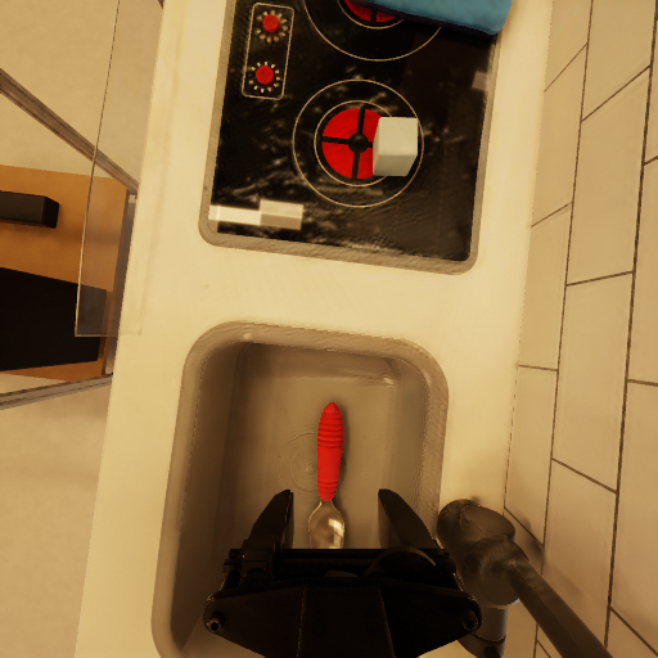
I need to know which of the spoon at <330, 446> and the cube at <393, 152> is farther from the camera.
The spoon.
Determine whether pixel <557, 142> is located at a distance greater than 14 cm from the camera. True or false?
True.
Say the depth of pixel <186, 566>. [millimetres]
206 mm.
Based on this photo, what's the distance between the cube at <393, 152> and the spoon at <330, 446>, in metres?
0.224 m.
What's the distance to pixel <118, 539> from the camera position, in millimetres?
195 mm.
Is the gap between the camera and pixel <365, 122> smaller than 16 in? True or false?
True.
